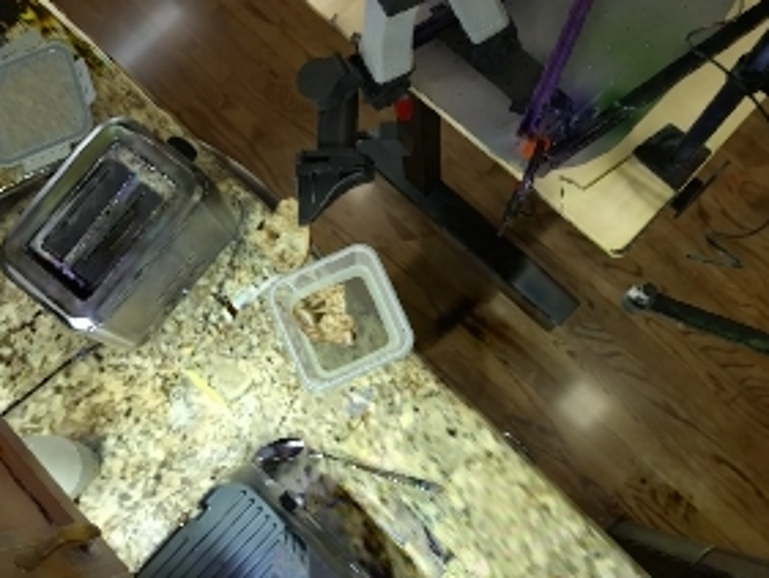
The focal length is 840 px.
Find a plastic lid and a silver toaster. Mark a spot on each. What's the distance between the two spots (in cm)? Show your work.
Plastic lid: pixel (67, 97), depth: about 133.9 cm
Silver toaster: pixel (105, 217), depth: about 108.2 cm
Difference across the image: about 23.9 cm
Depth difference = 133.9 - 108.2 = 25.7 cm
Total distance = sqrt(difference across the image^2 + depth difference^2) = sqrt(23.9^2 + 25.7^2) = 35.1 cm
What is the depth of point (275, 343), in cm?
120.3
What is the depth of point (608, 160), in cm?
123.7
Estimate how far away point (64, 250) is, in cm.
116.0
